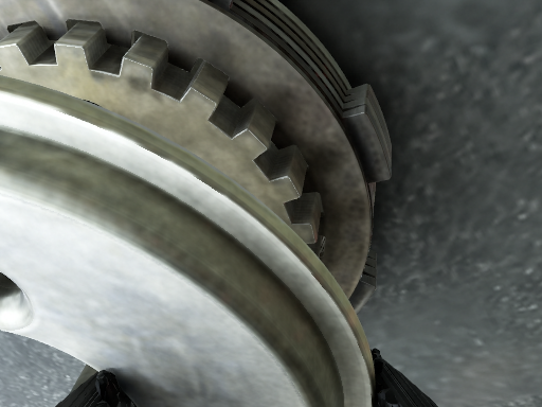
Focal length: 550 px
am I lined up on the dark curved band seen at (317,72) to within 1 inch
Return a boolean.
False
how far in front of the tool tip is the dark curved band seen at (317,72), along the approach
A rough figure will do. Say it as you would aloud.
One inch.
